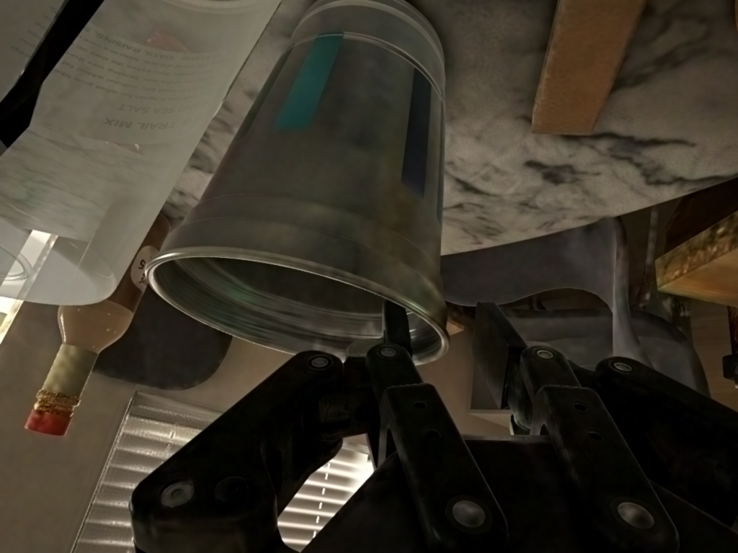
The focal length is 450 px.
Along the camera's viewing axis, the wooden block at (566, 75) is 7 in out.
Along the camera's viewing axis, the point at (662, 279) is 15 in out.
Along the camera's viewing axis, the point at (245, 180) is 5 in out.
Along the camera's viewing axis, the point at (197, 300) is 6 in out.
Along the camera's viewing axis, the point at (646, 230) is 59 in out.
